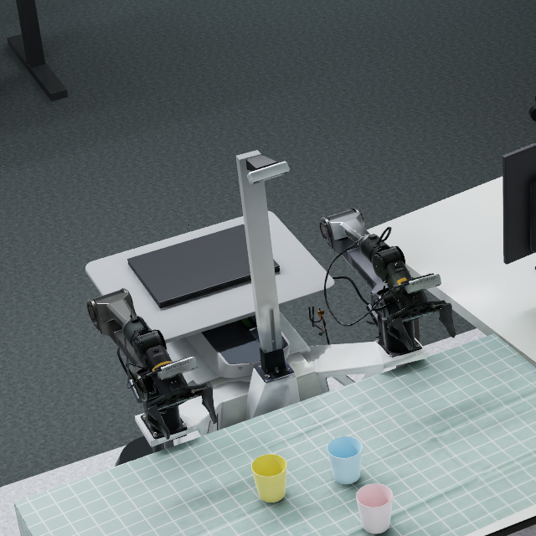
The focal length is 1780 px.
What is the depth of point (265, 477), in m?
3.735
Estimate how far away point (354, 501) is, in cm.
377.0
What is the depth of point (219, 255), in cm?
443.6
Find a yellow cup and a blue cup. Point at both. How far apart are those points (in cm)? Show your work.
Yellow cup: at (267, 484), depth ≈ 374.7 cm
Blue cup: at (347, 471), depth ≈ 378.8 cm
Difference across the image ≈ 17.1 cm
Depth difference = 378.8 - 374.7 = 4.1 cm
Distance = √(difference across the image² + depth difference²) = √(17.1² + 4.1²) = 17.6 cm
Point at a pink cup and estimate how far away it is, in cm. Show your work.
Position in the image: (370, 499)
Edges: (374, 483), (374, 533)
Span in pixels = 533 - 483 = 50 px
Real span ≈ 10.3 cm
Distance from the camera = focal length · real span / span in pixels = 1780 · 10.3 / 50 = 366.7 cm
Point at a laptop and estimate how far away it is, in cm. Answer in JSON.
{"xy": [185, 274], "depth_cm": 437.8}
